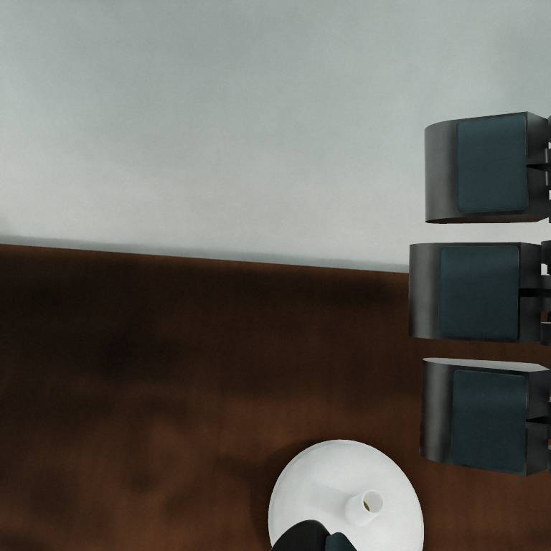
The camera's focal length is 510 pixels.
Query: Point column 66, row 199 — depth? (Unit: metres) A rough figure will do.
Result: ~0.33 metres
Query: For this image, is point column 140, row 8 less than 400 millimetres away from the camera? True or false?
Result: true
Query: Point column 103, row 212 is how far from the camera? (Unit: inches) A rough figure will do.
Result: ~13 inches
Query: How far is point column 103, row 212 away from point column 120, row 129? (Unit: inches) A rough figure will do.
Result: ~3 inches
